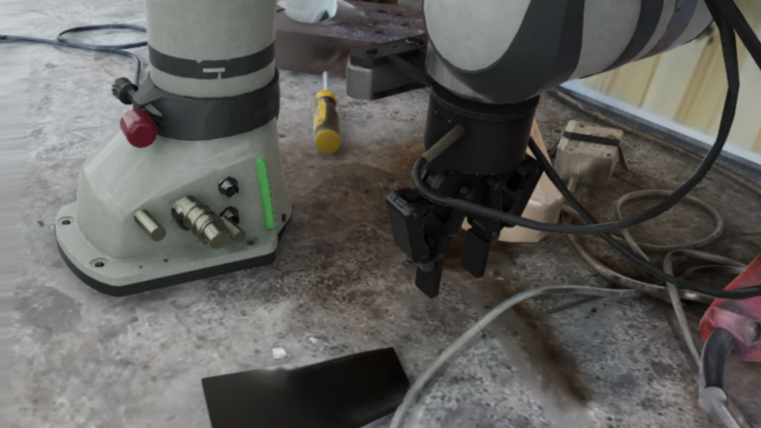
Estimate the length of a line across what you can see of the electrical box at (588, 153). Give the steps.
Actual size ~ 7.5 cm
Edge pixels: (554, 146), (624, 161)
Size in pixels = sqrt((624 - 554)**2 + (161 - 146)**2) = 72 px
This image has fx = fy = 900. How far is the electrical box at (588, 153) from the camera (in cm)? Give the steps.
Depth = focal length * actual size / size in pixels = 900 * 7.5 / 72 = 93.8 cm
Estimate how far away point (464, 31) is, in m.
0.45
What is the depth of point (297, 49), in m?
1.19
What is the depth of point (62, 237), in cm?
80.8
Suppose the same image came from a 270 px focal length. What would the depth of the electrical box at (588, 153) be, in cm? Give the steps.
Depth = focal length * actual size / size in pixels = 270 * 7.5 / 72 = 28.1 cm
